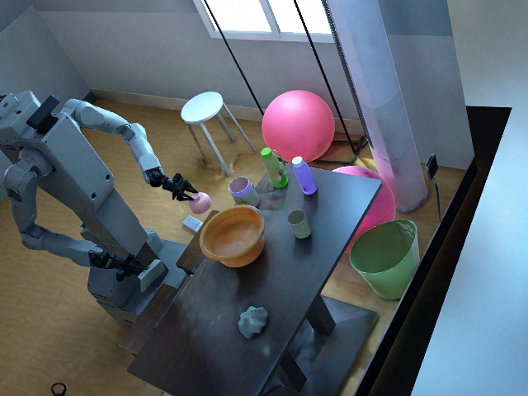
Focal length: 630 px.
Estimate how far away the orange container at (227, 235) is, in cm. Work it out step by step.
True size ≈ 27.5 cm
Edge pixels: (232, 206), (232, 267)
Size in pixels = 267 - 206 = 61 px
Distance = focal length · true size / size in pixels = 630 · 27.5 / 61 = 284.0 cm
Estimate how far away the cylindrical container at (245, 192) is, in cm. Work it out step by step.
True size ≈ 10.4 cm
Edge pixels: (233, 199), (254, 188)
Size in pixels = √((254 - 233)² + (199 - 188)²) = 24 px
Distance = focal length · true size / size in pixels = 630 · 10.4 / 24 = 273.0 cm
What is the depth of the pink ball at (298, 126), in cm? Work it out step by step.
True size ≈ 45.9 cm
Edge pixels: (261, 126), (334, 126)
Size in pixels = 334 - 261 = 73 px
Distance = focal length · true size / size in pixels = 630 · 45.9 / 73 = 396.1 cm
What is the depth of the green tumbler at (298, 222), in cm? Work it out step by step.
True size ≈ 12.4 cm
Edge pixels: (293, 211), (306, 237)
Size in pixels = √((306 - 293)² + (237 - 211)²) = 29 px
Distance = focal length · true size / size in pixels = 630 · 12.4 / 29 = 269.4 cm
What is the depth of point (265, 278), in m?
2.61
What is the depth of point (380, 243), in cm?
327.6
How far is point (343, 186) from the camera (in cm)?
280.8
